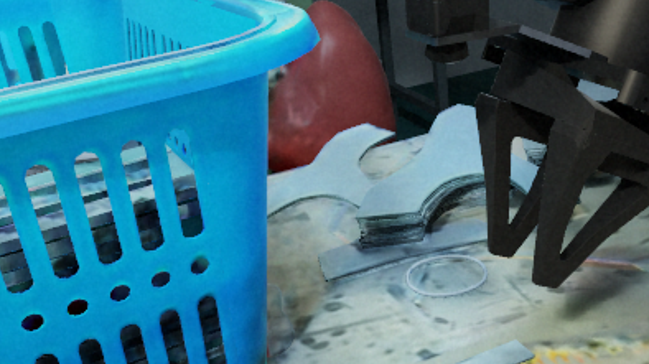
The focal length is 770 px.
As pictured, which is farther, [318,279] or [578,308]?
[318,279]

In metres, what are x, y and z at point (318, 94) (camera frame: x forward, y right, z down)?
(1.422, -0.010, -0.161)

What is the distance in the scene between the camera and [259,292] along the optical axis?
36.8 centimetres

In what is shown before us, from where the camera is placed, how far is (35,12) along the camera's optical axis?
23.78 inches

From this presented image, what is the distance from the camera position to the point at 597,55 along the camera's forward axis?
311 millimetres

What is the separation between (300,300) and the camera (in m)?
0.458

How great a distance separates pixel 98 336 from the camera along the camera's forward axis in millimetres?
329

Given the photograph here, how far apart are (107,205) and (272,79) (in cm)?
119.8

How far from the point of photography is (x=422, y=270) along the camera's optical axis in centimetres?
47.1

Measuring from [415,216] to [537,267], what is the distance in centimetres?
15.5

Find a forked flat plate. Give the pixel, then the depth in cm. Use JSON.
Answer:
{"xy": [333, 175], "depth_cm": 62.3}

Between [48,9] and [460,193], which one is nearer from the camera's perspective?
[460,193]

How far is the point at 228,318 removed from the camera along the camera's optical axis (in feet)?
1.175

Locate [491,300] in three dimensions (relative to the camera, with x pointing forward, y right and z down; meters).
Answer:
(0.430, 0.095, 0.067)

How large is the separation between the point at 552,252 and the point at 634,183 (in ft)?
0.158

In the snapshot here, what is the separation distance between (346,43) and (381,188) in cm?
93.3

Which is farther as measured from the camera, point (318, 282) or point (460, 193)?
point (460, 193)

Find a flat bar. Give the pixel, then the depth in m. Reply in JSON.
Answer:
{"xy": [503, 356], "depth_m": 0.378}

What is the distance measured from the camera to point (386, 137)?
2.263 ft
